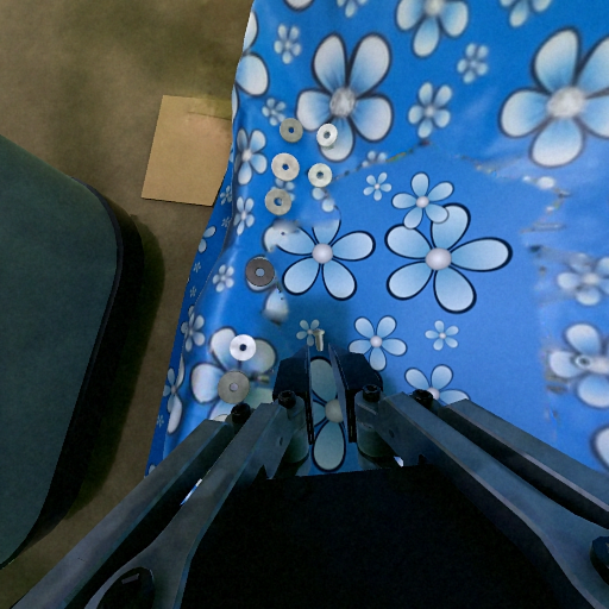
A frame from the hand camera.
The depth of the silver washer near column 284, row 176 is 0.15 m.
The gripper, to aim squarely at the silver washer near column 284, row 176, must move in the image up.
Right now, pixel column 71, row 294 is 0.32 m from the gripper tips.
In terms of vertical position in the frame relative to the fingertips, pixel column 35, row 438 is further down.
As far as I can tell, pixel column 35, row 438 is 0.27 m from the camera.
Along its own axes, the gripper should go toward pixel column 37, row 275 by 0.29 m to the left and 0.03 m up.
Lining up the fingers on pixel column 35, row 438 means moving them 0.33 m to the left and 0.16 m down.
